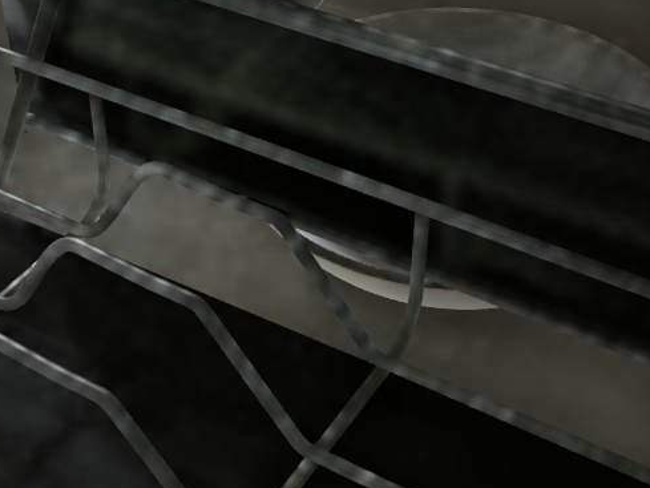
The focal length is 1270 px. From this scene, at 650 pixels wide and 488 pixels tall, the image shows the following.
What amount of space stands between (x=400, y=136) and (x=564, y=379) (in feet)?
0.35

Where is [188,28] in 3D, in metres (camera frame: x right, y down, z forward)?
(-0.031, -0.049, 0.289)

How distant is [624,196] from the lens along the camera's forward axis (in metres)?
0.25

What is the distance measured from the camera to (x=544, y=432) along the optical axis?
0.884 ft

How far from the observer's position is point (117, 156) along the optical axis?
328mm

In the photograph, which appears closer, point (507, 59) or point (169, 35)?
point (169, 35)

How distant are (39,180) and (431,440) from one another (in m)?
0.18

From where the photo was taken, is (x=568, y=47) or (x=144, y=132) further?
(x=568, y=47)

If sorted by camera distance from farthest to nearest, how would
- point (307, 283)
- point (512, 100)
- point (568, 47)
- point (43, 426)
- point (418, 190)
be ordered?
point (568, 47)
point (307, 283)
point (43, 426)
point (418, 190)
point (512, 100)

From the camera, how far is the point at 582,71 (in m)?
0.41

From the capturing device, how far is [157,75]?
0.30 m

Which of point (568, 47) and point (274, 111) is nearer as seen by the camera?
point (274, 111)

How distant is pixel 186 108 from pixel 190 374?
0.216 ft

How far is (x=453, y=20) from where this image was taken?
0.42m

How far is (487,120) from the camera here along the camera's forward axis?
0.26 meters

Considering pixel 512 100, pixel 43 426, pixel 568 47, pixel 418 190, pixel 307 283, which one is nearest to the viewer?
pixel 512 100

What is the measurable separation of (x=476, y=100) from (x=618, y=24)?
221 millimetres

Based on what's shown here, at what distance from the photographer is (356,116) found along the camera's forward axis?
27.8 cm

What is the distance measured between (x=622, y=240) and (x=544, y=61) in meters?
0.17

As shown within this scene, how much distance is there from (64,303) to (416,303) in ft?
0.32

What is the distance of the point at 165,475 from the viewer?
24.1 centimetres

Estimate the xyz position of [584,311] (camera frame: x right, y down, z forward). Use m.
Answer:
(0.056, 0.015, 0.278)

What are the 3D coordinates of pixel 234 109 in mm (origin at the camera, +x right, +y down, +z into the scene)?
(-21, -32, 297)
